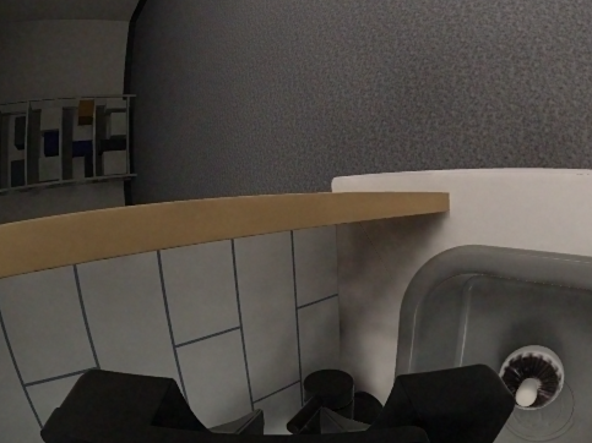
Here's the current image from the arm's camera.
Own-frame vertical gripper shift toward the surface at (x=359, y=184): up
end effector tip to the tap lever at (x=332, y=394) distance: 1.0 inches
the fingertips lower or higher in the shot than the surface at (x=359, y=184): lower
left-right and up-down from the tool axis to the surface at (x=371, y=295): right: 1.9 inches, up: 1.5 inches
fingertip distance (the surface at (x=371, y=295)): 3.3 inches
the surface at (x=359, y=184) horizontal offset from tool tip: right: 1.6 inches
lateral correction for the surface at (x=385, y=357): right
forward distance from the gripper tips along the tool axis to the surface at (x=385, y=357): 1.5 inches
